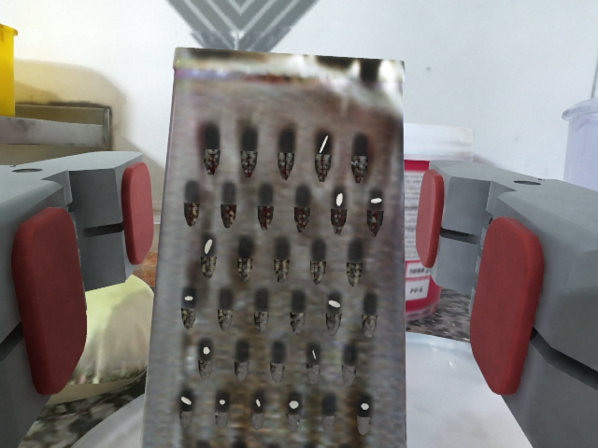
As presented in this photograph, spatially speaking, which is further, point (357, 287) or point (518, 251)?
point (357, 287)

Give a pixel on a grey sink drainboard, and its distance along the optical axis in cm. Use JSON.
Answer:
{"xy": [26, 117], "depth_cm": 55.2}

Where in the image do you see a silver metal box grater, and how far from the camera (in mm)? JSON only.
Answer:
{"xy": [250, 290], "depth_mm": 110}

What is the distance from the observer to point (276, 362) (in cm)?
11.2

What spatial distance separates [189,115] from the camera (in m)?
0.107

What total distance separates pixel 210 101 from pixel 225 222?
0.034 meters

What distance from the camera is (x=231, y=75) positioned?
10.7cm

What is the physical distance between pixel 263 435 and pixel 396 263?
63 millimetres

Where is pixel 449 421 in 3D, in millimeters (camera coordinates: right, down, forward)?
(90, 117, 229)

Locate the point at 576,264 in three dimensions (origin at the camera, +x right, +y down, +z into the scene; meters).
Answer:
(0.038, 0.006, 0.053)

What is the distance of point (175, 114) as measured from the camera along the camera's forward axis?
107 millimetres

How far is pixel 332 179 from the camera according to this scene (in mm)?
109

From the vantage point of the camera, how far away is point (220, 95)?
0.107 m

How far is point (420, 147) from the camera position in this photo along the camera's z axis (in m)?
0.328

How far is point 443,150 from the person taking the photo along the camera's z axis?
1.099ft

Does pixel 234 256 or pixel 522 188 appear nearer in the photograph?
pixel 522 188
